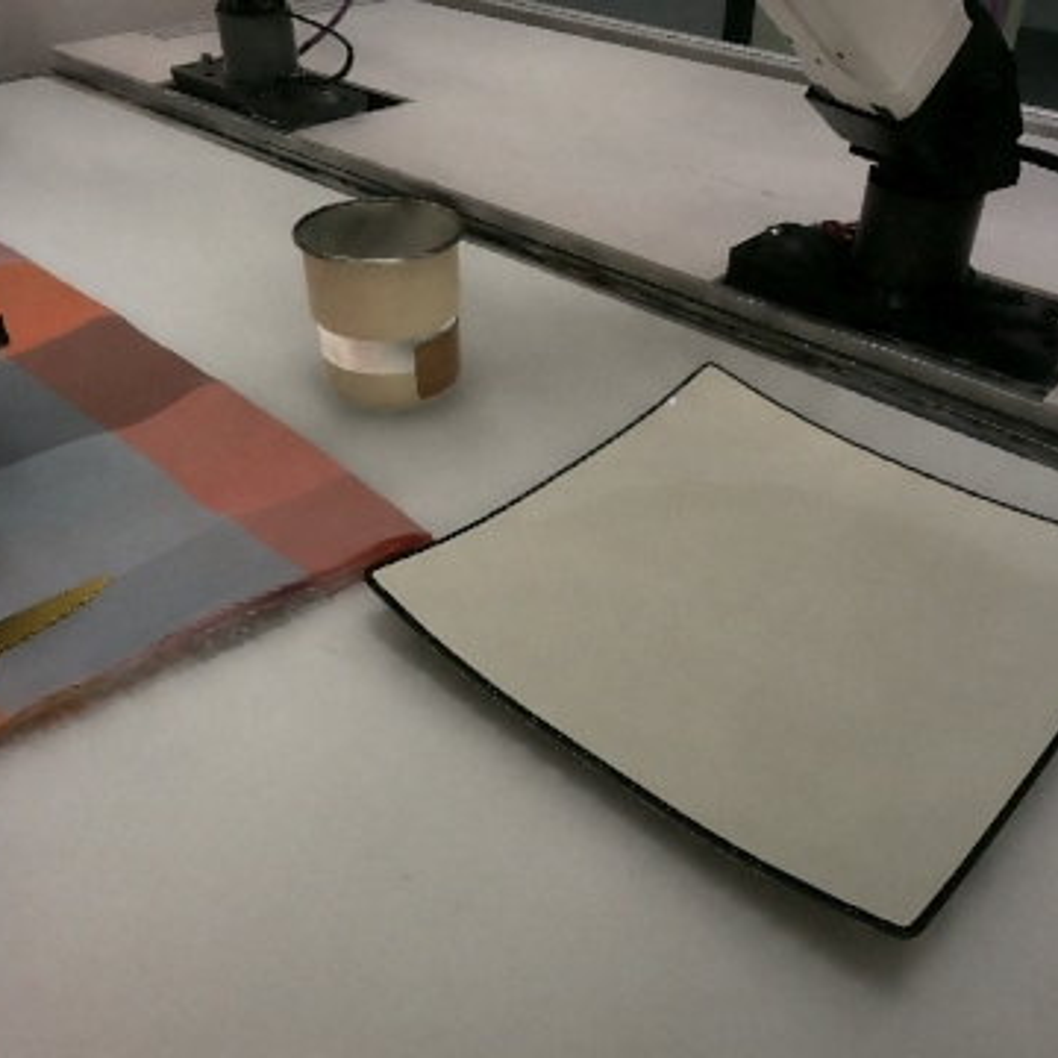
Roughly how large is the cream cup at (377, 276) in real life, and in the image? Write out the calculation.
Actual size ≈ 10.6 cm
Edge pixels: (377, 197), (377, 408)
Apparent size = 408 - 197 = 211 px
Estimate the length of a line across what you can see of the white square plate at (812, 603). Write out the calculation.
Actual size ≈ 21.7 cm
Edge pixels: (560, 470), (1048, 763)
Apparent size = sqrt((1048 - 560)^2 + (763 - 470)^2) = 569 px
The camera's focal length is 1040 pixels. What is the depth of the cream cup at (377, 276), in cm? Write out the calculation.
Depth = focal length * actual size / apparent size = 1040 * 10.6 / 211 = 52.2 cm
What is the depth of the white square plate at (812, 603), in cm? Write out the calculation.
Depth = focal length * actual size / apparent size = 1040 * 21.7 / 569 = 39.7 cm
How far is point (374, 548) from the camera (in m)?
0.405
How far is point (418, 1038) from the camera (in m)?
0.265
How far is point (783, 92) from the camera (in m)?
0.960
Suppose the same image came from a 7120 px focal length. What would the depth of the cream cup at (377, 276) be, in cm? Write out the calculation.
Depth = focal length * actual size / apparent size = 7120 * 10.6 / 211 = 357.7 cm
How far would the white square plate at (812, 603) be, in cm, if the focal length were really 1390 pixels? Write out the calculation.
Depth = focal length * actual size / apparent size = 1390 * 21.7 / 569 = 53.0 cm
